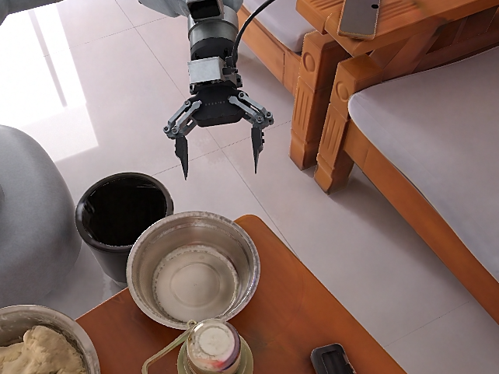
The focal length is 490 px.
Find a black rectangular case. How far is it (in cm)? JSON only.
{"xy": [335, 365], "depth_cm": 74.7}
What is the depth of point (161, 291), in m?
0.856
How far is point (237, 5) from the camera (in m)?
0.728
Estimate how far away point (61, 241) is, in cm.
122.5
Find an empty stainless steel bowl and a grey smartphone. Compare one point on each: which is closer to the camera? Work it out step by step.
Empty stainless steel bowl: pixel (200, 284), depth ≈ 85.9 cm
Grey smartphone: pixel (359, 3), depth ≈ 109.0 cm
Depths: 85.9 < 109.0
Closer: empty stainless steel bowl
